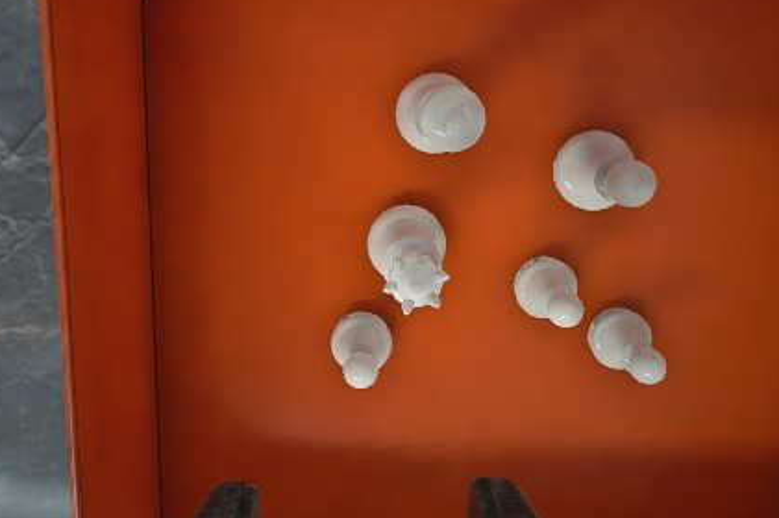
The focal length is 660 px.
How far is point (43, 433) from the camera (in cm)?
18.7
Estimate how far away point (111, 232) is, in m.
0.147
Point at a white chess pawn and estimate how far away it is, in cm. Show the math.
Pixel: (633, 348)
Edges: (618, 368), (643, 318)
Size in pixels = √((643 - 618)² + (368 - 318)²) = 56 px
Physical size ≈ 1.5 cm
Distance = focal length · physical size / size in pixels = 660 · 1.5 / 56 = 17.7 cm
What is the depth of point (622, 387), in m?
0.181
